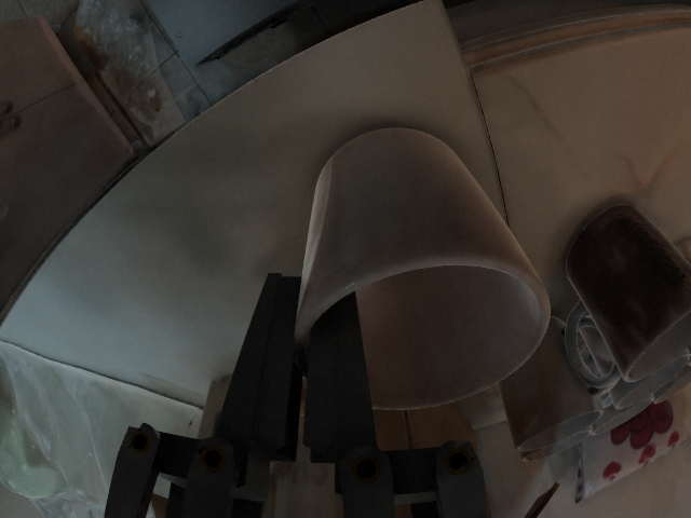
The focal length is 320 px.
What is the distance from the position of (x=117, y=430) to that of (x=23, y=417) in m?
0.29

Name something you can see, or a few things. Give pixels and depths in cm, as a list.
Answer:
- bubble wrap (104, 28): 59.1 cm
- dark mug (650, 280): 12.1 cm

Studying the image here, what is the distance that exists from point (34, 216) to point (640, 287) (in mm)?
901

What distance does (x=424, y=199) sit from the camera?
0.09 metres

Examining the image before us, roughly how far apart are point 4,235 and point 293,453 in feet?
2.40

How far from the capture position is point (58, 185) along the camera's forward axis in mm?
532

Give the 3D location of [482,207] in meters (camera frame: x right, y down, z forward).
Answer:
(0.041, -0.015, 0.089)

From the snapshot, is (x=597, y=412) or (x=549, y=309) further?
(x=597, y=412)

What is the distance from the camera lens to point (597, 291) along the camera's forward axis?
157 mm

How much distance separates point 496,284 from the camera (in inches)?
4.85

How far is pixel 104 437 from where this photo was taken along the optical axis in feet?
0.88

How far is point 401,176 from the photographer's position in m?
0.10

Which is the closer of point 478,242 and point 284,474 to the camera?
point 478,242

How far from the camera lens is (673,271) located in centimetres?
11.2

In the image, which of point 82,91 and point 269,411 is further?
point 82,91

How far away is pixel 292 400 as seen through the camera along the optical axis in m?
0.09

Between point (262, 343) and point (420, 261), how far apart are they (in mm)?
48

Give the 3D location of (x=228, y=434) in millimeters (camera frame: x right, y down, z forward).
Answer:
(-27, 41, 64)
